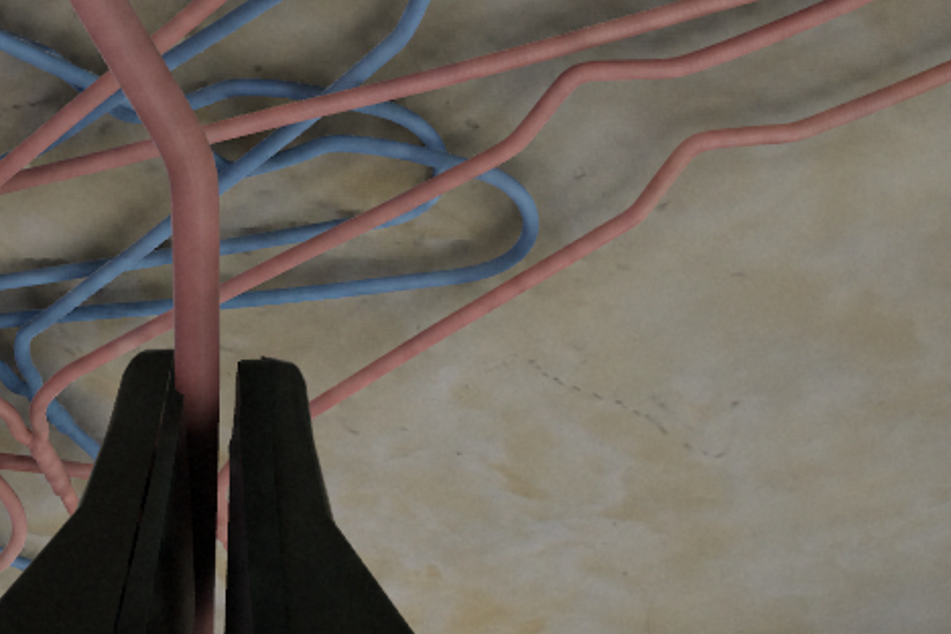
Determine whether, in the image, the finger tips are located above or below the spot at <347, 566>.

Above.

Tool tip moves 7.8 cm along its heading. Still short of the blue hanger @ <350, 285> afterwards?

Yes.

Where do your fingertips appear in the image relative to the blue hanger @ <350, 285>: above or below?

Below.

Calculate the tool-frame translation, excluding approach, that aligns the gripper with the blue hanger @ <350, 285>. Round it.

Right by 3 cm, then down by 8 cm.

